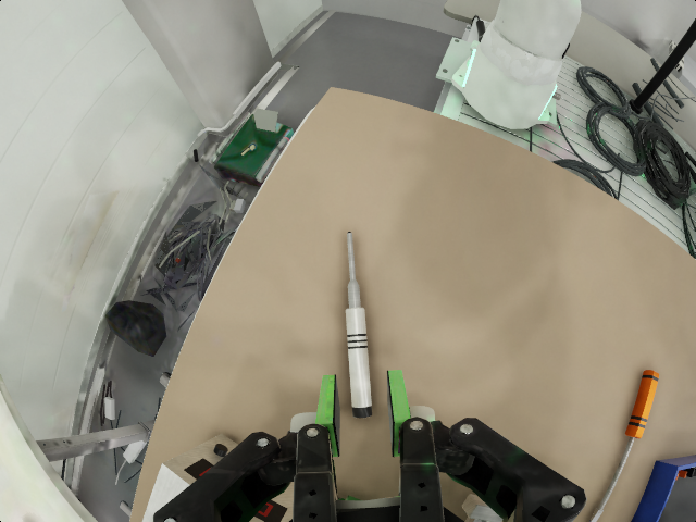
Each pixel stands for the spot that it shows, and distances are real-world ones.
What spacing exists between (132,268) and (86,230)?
0.354m

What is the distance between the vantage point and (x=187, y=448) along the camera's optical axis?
18.4 centimetres

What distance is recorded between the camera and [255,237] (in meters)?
0.231

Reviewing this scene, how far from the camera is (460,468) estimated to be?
0.090 metres

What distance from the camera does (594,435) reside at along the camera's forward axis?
0.540 feet

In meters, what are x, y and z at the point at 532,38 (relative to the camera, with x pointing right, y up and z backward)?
(0.232, 0.280, -0.251)

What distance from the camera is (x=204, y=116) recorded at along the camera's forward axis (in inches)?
49.42

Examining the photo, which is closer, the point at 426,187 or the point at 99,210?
the point at 426,187

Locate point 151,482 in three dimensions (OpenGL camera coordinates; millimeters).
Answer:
(-175, -197, -173)

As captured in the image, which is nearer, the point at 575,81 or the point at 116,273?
the point at 575,81

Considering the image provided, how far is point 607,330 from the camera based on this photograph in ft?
0.624

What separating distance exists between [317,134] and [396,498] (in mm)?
270

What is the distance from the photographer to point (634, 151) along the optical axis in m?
0.387

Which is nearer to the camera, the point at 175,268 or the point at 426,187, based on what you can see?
the point at 426,187

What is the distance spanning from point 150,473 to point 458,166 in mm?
388

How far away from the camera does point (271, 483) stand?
9.3 centimetres

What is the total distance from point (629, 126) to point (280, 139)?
126.5 centimetres
